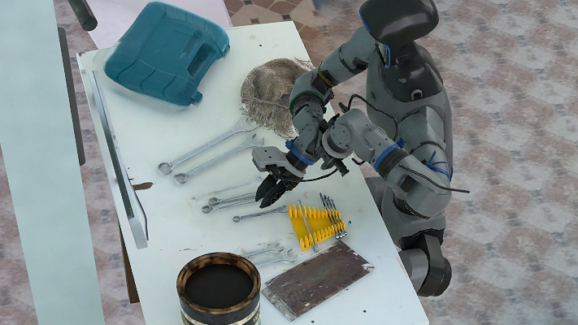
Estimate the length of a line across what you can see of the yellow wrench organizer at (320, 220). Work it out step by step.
Actual span ≈ 10.0 cm
Opposite edges: (293, 228), (339, 211)
Span in pixels = √((339 − 293)² + (228 − 211)²) = 49 px
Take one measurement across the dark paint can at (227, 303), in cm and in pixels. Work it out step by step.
Actual span ≈ 14.7 cm
Opposite edges: (179, 303), (259, 303)
Span in pixels = 259 − 179 = 80 px
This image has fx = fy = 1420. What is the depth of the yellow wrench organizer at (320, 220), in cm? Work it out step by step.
Distance = focal length × actual span ÷ span in pixels = 1420 × 10.0 ÷ 49 = 289.8 cm
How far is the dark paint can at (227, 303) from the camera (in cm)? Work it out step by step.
Distance = focal length × actual span ÷ span in pixels = 1420 × 14.7 ÷ 80 = 260.9 cm
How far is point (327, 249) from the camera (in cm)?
281.1
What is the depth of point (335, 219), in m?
2.874
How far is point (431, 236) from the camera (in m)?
2.968
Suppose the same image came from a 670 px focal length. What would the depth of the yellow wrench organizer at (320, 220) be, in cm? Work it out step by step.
Distance = focal length × actual span ÷ span in pixels = 670 × 10.0 ÷ 49 = 136.7 cm
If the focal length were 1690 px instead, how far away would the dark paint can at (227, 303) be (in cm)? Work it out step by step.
Distance = focal length × actual span ÷ span in pixels = 1690 × 14.7 ÷ 80 = 310.5 cm
